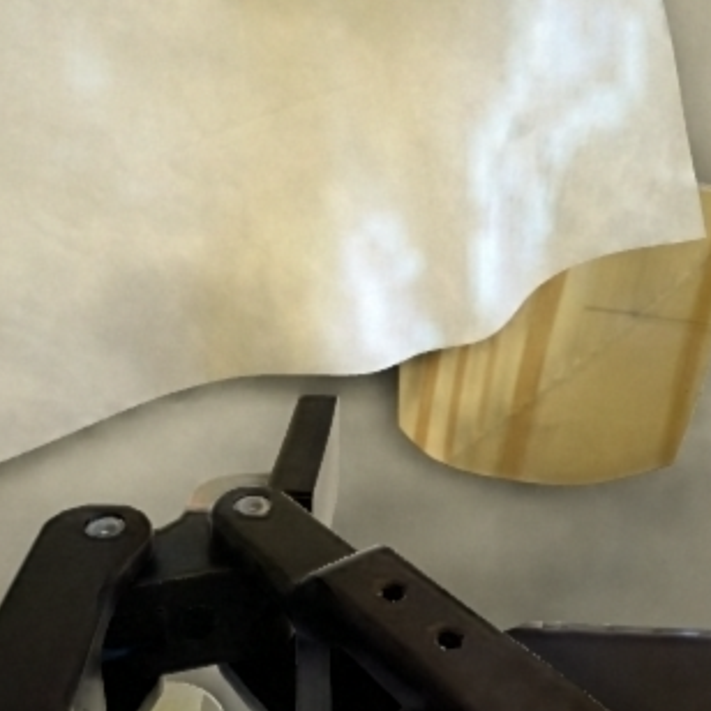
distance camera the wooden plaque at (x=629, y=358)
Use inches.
6.6 in
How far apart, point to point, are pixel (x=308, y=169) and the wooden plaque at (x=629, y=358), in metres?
0.074 m
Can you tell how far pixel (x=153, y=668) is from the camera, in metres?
0.111 m
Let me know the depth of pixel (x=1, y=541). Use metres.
0.205 m
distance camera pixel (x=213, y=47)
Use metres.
0.158 m
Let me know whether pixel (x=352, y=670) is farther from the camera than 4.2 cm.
Yes
